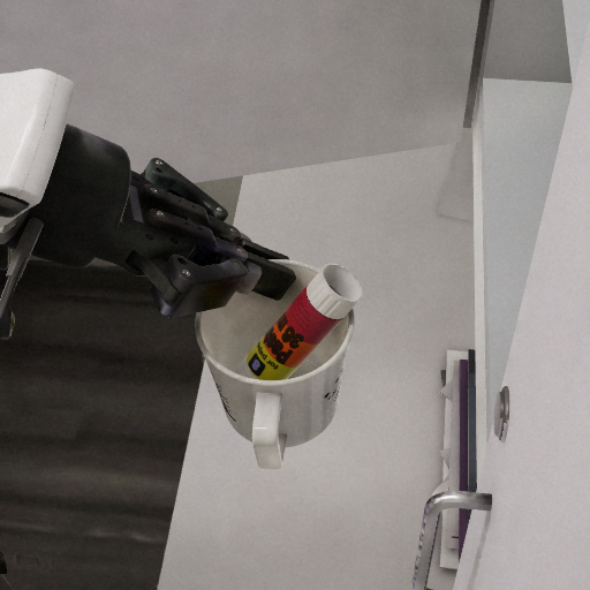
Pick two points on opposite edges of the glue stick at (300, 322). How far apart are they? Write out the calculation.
Real size ≈ 2.9 cm
Edge pixels: (285, 308), (321, 341)
Apparent size = √((321 - 285)² + (341 - 308)²) = 49 px
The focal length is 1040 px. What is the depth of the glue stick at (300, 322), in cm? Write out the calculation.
Depth = focal length × real size / apparent size = 1040 × 2.9 / 49 = 61.6 cm
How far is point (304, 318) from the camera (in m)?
0.607
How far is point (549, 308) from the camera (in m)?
0.358
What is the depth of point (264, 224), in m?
1.530
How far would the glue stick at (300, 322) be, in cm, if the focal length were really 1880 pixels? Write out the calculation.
Depth = focal length × real size / apparent size = 1880 × 2.9 / 49 = 111.3 cm
